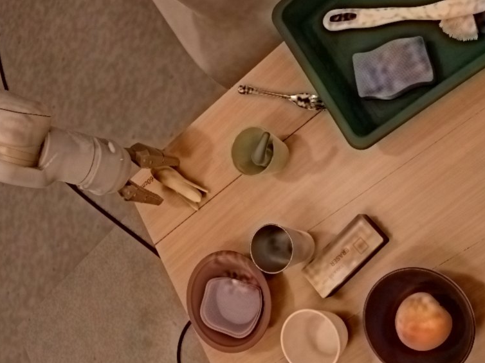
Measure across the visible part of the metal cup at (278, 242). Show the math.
Physical span ≈ 6.9 cm
Edges: (270, 223), (290, 267)
Span in pixels = √((290 − 270)² + (267 − 223)²) = 48 px
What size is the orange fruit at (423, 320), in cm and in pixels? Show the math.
Physical span ≈ 7.0 cm
Edges: (404, 343), (439, 303)
Span in pixels = √((439 − 404)² + (343 − 303)²) = 53 px
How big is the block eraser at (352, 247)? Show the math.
Physical span ≈ 13.4 cm
Edges: (313, 287), (376, 225)
Span in pixels = √((376 − 313)² + (287 − 225)²) = 88 px
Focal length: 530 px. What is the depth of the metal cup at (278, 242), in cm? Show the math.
Distance = focal length × physical span ÷ span in pixels = 530 × 6.9 ÷ 48 = 76.2 cm
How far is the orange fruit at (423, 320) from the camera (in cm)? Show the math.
Distance = focal length × physical span ÷ span in pixels = 530 × 7.0 ÷ 53 = 70.0 cm
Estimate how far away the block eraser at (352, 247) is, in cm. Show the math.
Distance = focal length × physical span ÷ span in pixels = 530 × 13.4 ÷ 88 = 80.7 cm
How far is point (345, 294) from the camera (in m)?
0.81
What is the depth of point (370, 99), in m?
0.80
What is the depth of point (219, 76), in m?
1.22
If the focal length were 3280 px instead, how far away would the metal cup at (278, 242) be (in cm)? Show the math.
Distance = focal length × physical span ÷ span in pixels = 3280 × 6.9 ÷ 48 = 471.5 cm
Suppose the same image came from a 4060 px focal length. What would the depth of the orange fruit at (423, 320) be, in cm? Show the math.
Distance = focal length × physical span ÷ span in pixels = 4060 × 7.0 ÷ 53 = 536.2 cm
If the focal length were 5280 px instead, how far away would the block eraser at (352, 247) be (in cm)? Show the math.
Distance = focal length × physical span ÷ span in pixels = 5280 × 13.4 ÷ 88 = 804.0 cm
